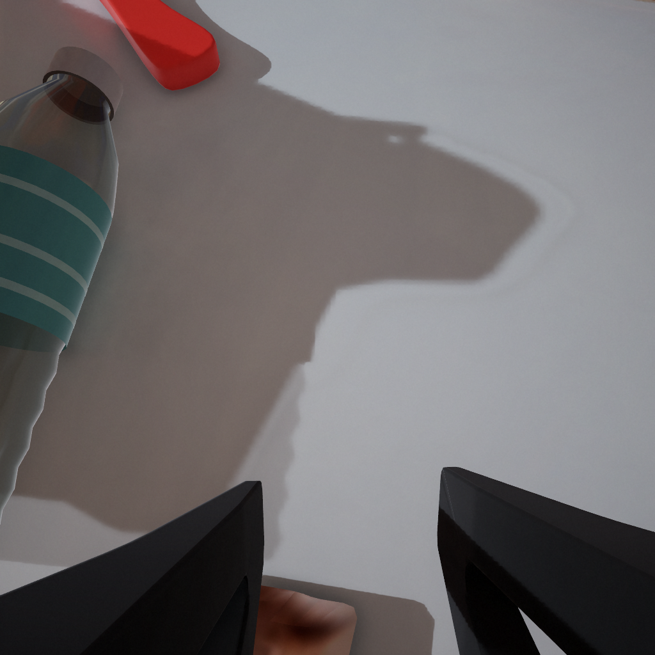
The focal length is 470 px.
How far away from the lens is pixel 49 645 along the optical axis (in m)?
0.03

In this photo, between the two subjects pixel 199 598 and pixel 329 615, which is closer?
pixel 199 598

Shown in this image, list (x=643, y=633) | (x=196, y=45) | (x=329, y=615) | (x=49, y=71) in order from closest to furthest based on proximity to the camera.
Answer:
1. (x=643, y=633)
2. (x=329, y=615)
3. (x=49, y=71)
4. (x=196, y=45)

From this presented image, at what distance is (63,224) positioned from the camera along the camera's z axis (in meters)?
0.17

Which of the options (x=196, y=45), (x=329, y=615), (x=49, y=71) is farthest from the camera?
(x=196, y=45)

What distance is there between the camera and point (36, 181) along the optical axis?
0.16 metres

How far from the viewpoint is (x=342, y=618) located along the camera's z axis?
150 mm

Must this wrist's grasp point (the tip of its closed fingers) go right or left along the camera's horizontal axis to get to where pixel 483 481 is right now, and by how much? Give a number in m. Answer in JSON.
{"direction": "right", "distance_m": 0.016}

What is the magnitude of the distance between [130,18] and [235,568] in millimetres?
282

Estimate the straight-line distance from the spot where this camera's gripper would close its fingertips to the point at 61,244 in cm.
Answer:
14.6

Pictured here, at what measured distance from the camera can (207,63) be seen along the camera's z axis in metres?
0.24

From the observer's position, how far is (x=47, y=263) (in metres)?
0.16

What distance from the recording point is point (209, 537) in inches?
1.76

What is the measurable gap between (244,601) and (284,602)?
10.5cm

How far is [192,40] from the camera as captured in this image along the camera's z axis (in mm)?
239

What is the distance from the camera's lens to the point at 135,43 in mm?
239

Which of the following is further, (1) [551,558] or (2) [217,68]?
(2) [217,68]

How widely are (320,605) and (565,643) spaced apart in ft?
0.44

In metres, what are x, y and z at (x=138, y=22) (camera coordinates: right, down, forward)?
(-0.098, -0.158, 0.242)

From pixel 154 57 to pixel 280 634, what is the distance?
25.8 cm

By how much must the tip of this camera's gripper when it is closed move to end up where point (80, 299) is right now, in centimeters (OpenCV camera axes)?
(-9.9, -4.1, 10.3)

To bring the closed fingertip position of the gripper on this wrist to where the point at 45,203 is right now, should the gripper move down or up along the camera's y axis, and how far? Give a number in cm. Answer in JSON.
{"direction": "up", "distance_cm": 7.3}

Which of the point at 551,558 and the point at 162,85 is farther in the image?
the point at 162,85

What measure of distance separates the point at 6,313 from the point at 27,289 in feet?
0.03

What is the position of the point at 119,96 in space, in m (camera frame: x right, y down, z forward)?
(-0.095, -0.105, 0.212)

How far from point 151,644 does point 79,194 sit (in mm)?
177

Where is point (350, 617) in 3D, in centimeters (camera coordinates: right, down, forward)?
(0.7, 9.4, 15.1)
